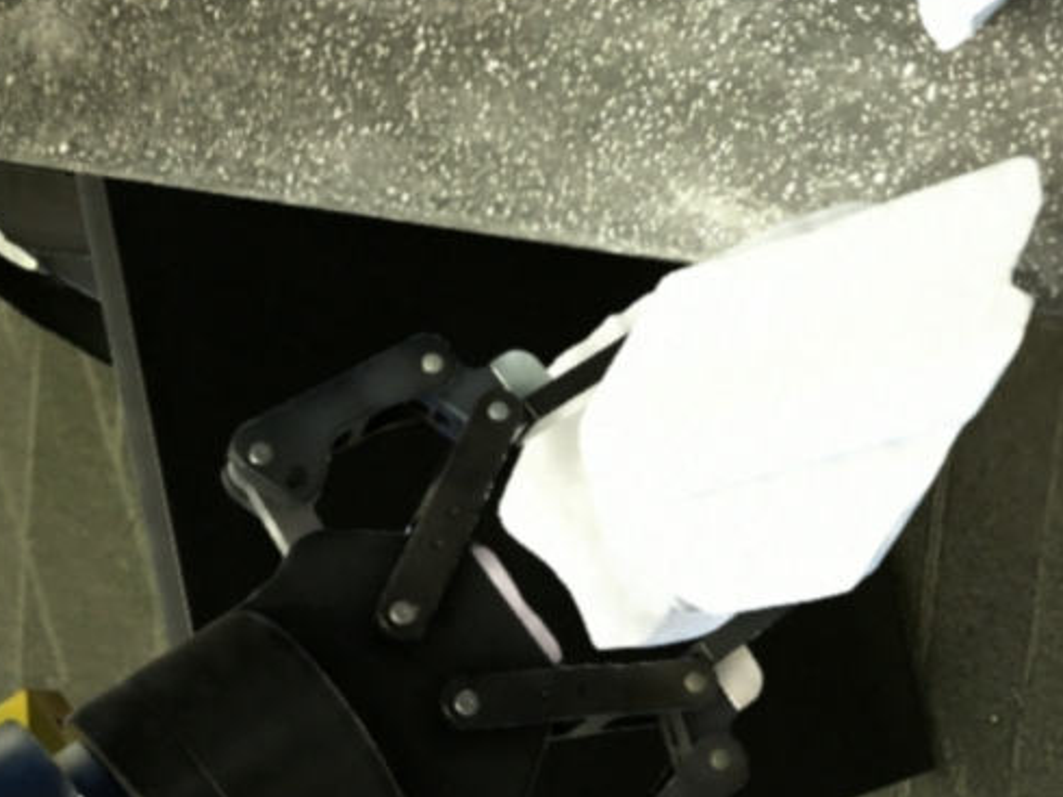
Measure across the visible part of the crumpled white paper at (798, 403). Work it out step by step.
Physical size ≈ 8.4 cm
Endpoints: (728, 249), (874, 568)
Apparent size = sqrt((874 - 728)^2 + (568 - 249)^2) = 351 px
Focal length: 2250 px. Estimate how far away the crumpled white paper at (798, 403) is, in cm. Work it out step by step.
Depth = focal length * physical size / apparent size = 2250 * 8.4 / 351 = 53.8 cm
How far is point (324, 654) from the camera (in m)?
0.52
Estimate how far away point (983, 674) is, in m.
1.63
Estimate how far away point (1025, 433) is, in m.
1.60
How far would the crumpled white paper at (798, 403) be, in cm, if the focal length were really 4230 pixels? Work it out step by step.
Depth = focal length * physical size / apparent size = 4230 * 8.4 / 351 = 101.2 cm
